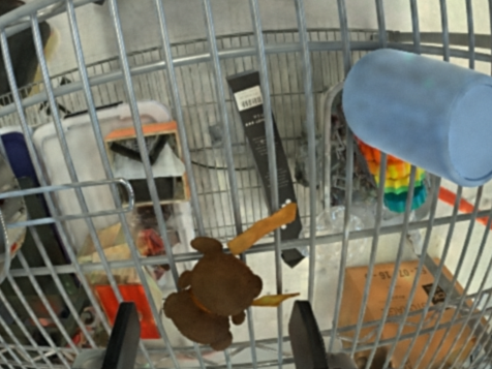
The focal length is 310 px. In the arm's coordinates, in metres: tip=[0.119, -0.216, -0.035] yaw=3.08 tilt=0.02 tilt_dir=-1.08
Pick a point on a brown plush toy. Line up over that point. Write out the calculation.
Brown plush toy: pixel (218, 286)
Where the gripper would land: (214, 286)
Error right in the image ≈ 0.002 m
Error up in the image ≈ 0.000 m
Image right, in the arm's axes = (cos(yaw), sin(yaw)) = (cos(3.08), sin(3.08)) = (-0.998, 0.062)
Image up, in the arm's axes = (-sin(yaw), cos(yaw)) = (-0.062, -0.998)
Move = error right * image right + error up * image up = 0.002 * (-0.998, 0.062) + 0.000 * (-0.062, -0.998) = (-0.002, 0.000) m
New position = tip + move = (0.119, -0.216) + (-0.002, 0.000) = (0.117, -0.216) m
Length of the move = sqrt((-0.002)^2 + 0.000^2) = 0.002 m
Lined up before moving (within 0.02 m)? 0.002 < 0.02, so yes
